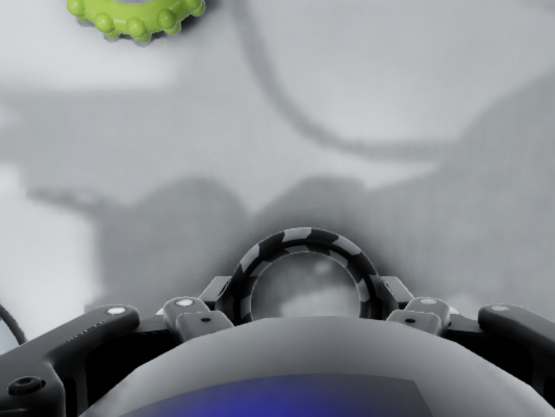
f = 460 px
Checking: how far is the surface at (329, 60) from my camera right now in centimetres?
=> ~17.9cm
what's the real distance the surface at (41, 365) to the surface at (329, 60)
[centimetres]
=> ~14.1cm
Guess how far the surface at (244, 161) is from the lens. [centimetres]
=> ~18.4cm
The surface at (149, 175) and the surface at (368, 334): which is further from the camera?
=> the surface at (149, 175)
Quick one: depth of the surface at (41, 365) in centimetres?
=> ~9.6cm
Guess how far the surface at (276, 29) is from the lens. [centimetres]
=> ~18.0cm
how far away is the surface at (50, 275) from the camera in this shot
[centimetres]
=> ~19.3cm
I'm wondering how far the surface at (244, 161) is from the surface at (276, 29). [centimetres]
=> ~5.3cm
